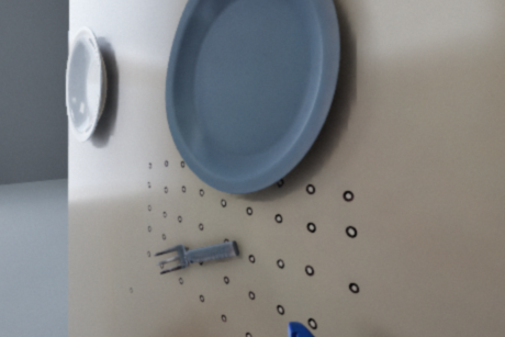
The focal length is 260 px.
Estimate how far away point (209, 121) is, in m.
0.220
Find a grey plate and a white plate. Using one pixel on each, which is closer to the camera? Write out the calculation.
Grey plate: at (223, 103), depth ~ 20.7 cm
White plate: at (93, 88), depth ~ 40.9 cm
Compare the depths: 20.7 < 40.9
Answer: grey plate
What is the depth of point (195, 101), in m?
0.232
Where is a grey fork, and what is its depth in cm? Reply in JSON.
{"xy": [231, 249], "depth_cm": 20.1}
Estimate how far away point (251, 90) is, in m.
0.187
